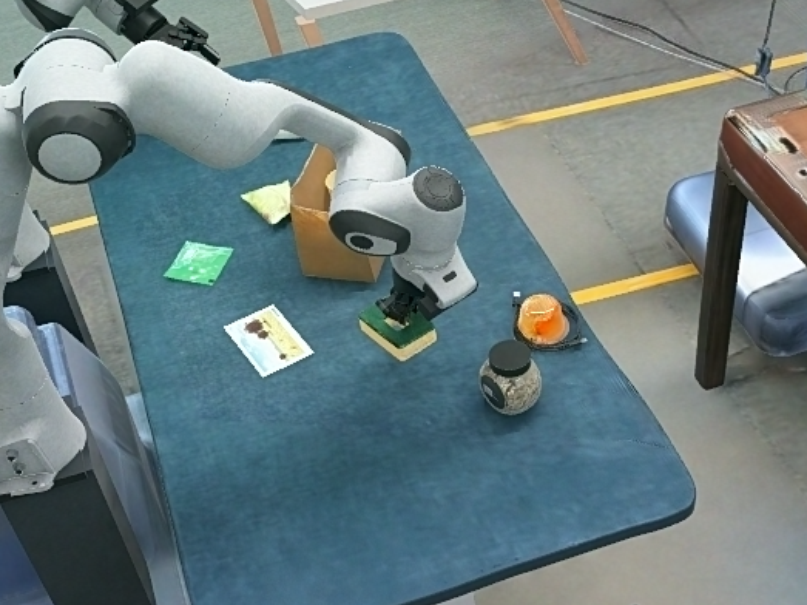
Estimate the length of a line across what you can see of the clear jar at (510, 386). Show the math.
Real span ≈ 9.7 cm
Edge pixels: (480, 386), (541, 386)
Apparent span = 541 - 480 = 61 px
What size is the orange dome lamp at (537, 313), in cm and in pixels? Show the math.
Real span ≈ 8.3 cm
Edge pixels: (529, 296), (552, 342)
Apparent span = sqrt((552 - 529)^2 + (342 - 296)^2) = 51 px
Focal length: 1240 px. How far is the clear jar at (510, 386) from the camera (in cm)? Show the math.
Depth = focal length * real span / apparent span = 1240 * 9.7 / 61 = 197.2 cm
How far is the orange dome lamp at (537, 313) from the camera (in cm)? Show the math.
Depth = focal length * real span / apparent span = 1240 * 8.3 / 51 = 201.8 cm
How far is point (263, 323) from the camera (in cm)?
205.1
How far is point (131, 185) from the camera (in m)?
2.32
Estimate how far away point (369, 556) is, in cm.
172.3
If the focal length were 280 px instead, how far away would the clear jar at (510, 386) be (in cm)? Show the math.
Depth = focal length * real span / apparent span = 280 * 9.7 / 61 = 44.5 cm
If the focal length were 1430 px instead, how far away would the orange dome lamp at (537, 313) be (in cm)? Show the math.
Depth = focal length * real span / apparent span = 1430 * 8.3 / 51 = 232.7 cm
